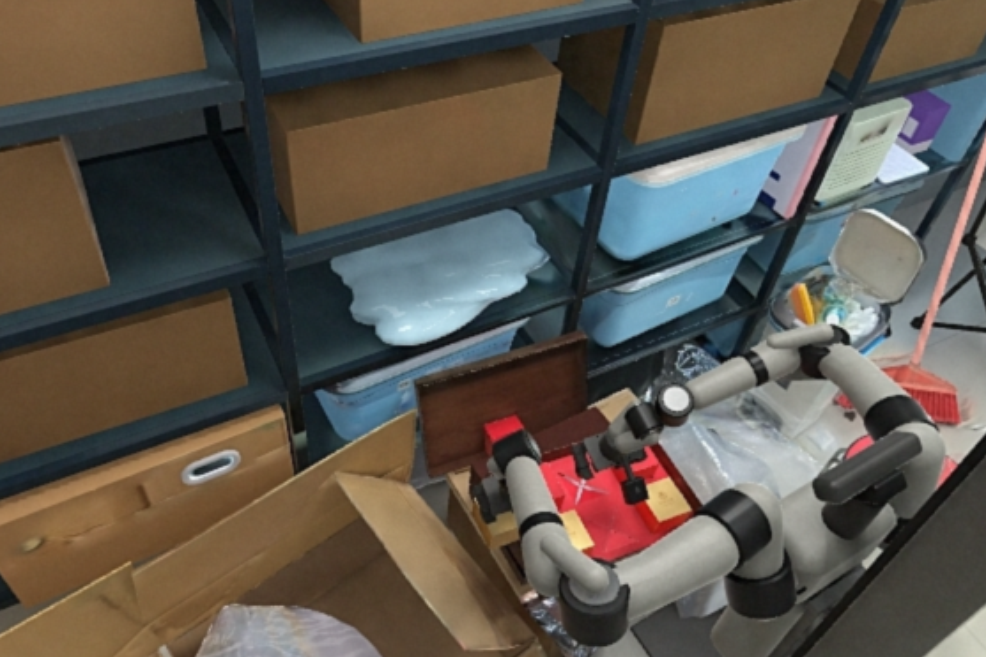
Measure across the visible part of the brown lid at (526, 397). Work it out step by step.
Real span ≈ 40.6 cm
Edges: (419, 429), (587, 380)
Span in the image = sqrt((587 - 419)^2 + (429 - 380)^2) = 175 px
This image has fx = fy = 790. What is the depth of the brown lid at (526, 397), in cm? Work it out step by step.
Distance from the camera = focal length * real span / span in the image = 790 * 40.6 / 175 = 183.3 cm
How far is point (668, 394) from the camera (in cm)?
138.5
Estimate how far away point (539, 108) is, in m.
1.364
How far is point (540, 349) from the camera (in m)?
1.739
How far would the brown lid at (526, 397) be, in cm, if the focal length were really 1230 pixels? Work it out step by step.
Distance from the camera = focal length * real span / span in the image = 1230 * 40.6 / 175 = 285.4 cm
